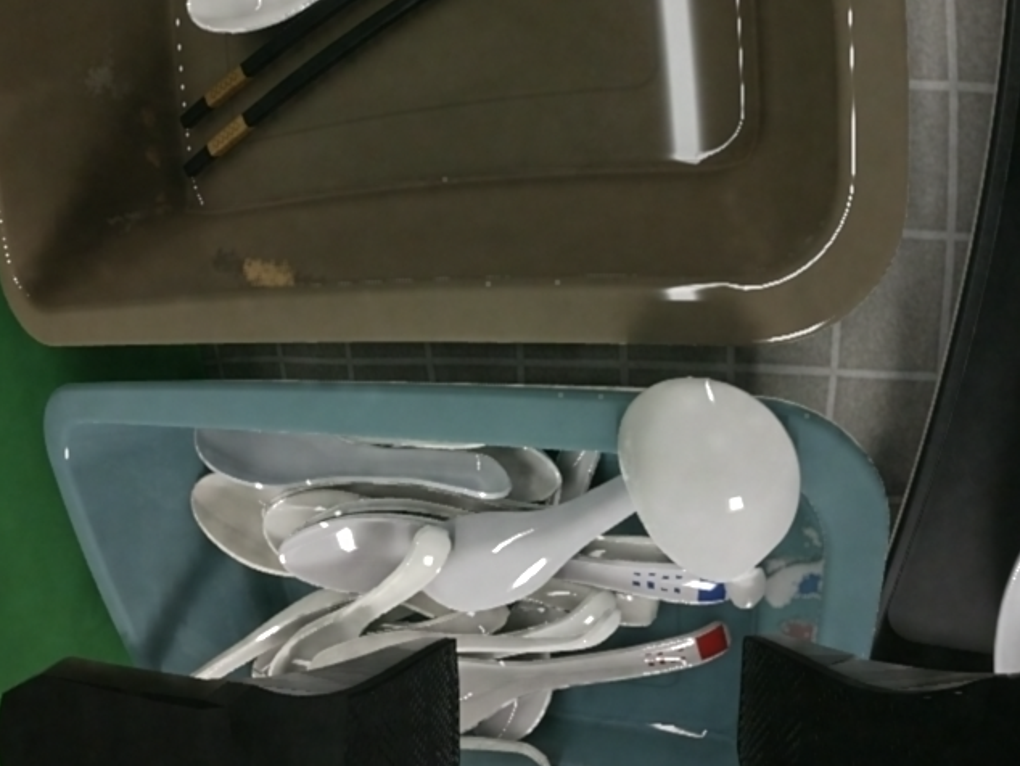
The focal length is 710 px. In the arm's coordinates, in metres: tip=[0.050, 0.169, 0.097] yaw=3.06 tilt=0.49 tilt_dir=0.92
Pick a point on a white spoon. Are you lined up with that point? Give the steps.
White spoon: pixel (715, 459)
Where the gripper would land: (664, 532)
Error right in the picture ≈ 0.010 m
Error up in the picture ≈ 0.024 m
Picture right, in the arm's axes = (cos(yaw), sin(yaw)) = (cos(3.06), sin(3.06)) = (-0.997, 0.082)
Picture up, in the arm's axes = (-sin(yaw), cos(yaw)) = (-0.082, -0.997)
Move = error right × picture right + error up × picture up = 0.010 × (-0.997, 0.082) + 0.024 × (-0.082, -0.997) = (-0.012, -0.023) m
Goal = tip + move = (0.050, 0.169) + (-0.012, -0.023) = (0.038, 0.146) m
Distance to move = √((-0.012)² + (-0.023)²) = 0.026 m
Lined up (within 0.02 m)? 0.026 ≥ 0.02, so no
